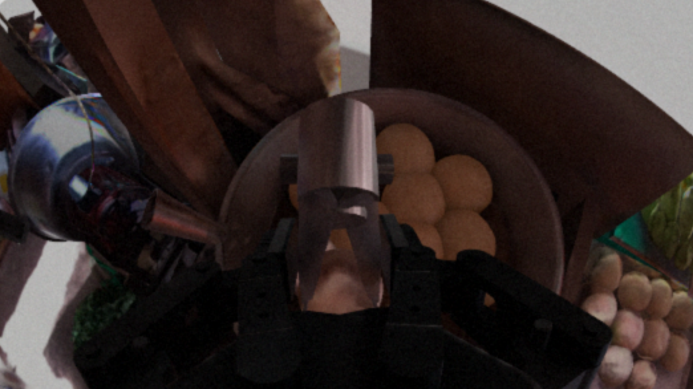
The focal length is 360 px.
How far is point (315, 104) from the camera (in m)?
0.05
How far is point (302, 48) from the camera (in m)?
0.40
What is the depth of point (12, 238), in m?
0.22
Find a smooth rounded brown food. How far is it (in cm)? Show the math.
Position in the image: (414, 187)
Opposite edges: (382, 192), (444, 201)
Span in the image = √((444 − 382)² + (201 − 192)²) = 63 px
Actual span ≈ 7.3 cm
Depth = focal length × actual span / span in the image = 360 × 7.3 / 63 = 41.7 cm
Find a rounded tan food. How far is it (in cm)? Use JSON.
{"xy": [604, 259], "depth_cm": 47.6}
